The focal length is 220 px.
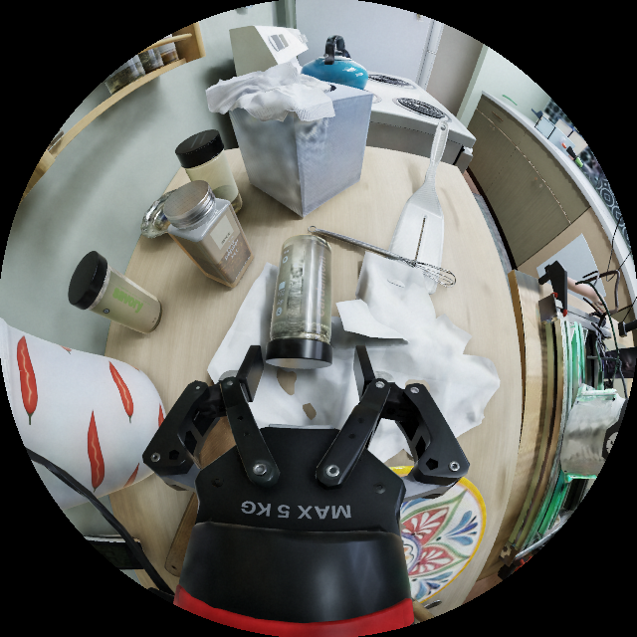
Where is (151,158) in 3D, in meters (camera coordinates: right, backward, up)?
(-0.274, -0.221, 0.263)

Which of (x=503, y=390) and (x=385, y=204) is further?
(x=385, y=204)

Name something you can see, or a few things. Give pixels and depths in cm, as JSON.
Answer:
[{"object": "blue grey tissue box", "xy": [276, 117], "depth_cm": 12.0}, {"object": "spice jar", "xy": [290, 314], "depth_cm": 15.3}, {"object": "white spatula", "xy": [404, 238], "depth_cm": 23.1}]

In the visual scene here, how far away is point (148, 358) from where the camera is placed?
0.19 metres

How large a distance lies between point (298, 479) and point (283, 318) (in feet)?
0.35

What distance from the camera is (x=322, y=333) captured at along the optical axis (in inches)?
6.13

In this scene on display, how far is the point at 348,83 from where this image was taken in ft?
1.12

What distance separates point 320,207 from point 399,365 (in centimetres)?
20.1

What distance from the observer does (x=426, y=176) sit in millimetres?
238

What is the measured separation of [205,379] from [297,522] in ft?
0.56

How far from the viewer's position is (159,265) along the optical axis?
0.23m

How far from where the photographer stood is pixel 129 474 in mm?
101

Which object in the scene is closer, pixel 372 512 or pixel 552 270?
pixel 372 512

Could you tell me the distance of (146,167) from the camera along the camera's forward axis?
218mm

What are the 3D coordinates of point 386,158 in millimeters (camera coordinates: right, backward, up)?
(113, -287, 264)

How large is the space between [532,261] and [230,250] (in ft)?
6.14

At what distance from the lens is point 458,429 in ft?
0.55

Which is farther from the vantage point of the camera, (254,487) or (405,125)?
(405,125)
